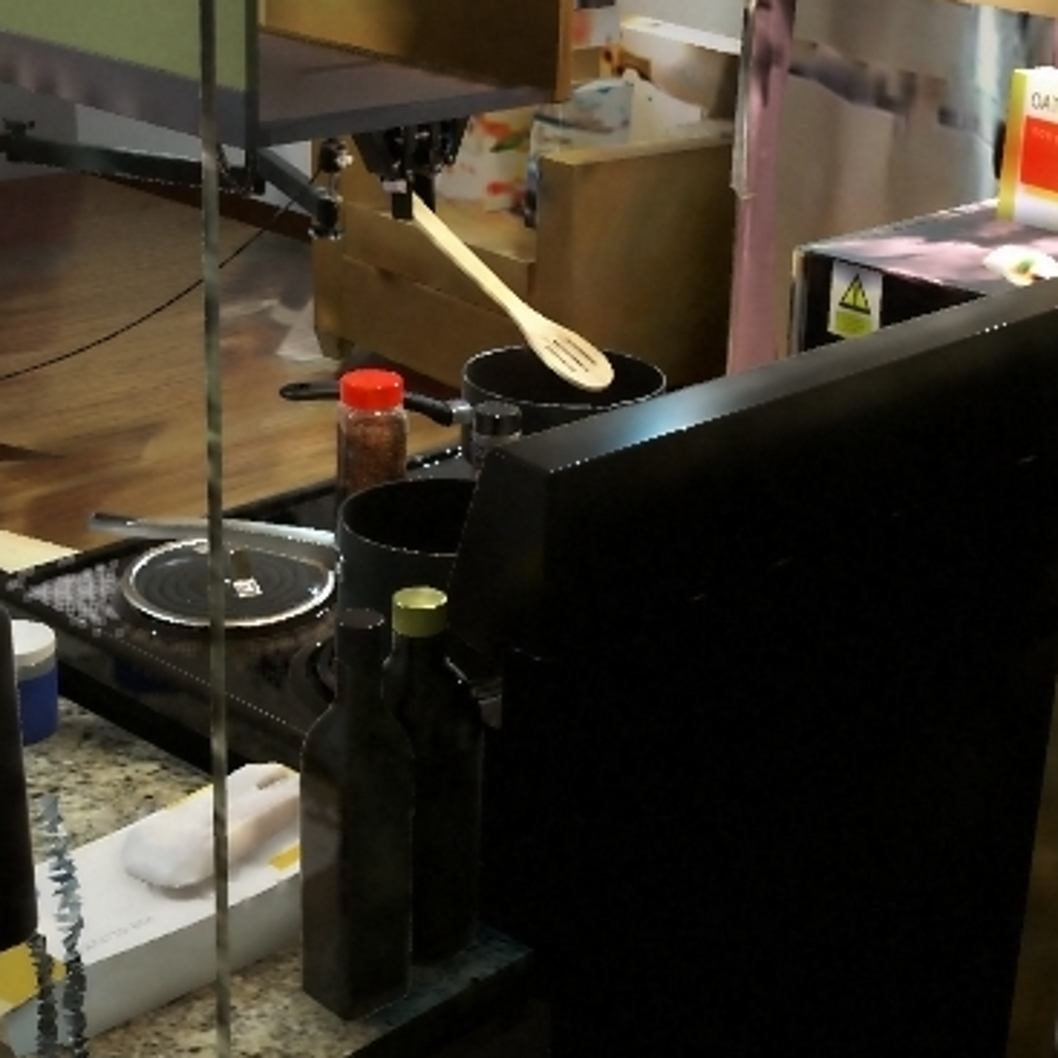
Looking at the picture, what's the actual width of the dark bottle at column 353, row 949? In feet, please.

0.2ft

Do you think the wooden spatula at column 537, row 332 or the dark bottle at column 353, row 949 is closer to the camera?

the dark bottle

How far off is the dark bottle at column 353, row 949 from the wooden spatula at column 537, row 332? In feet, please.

2.3ft

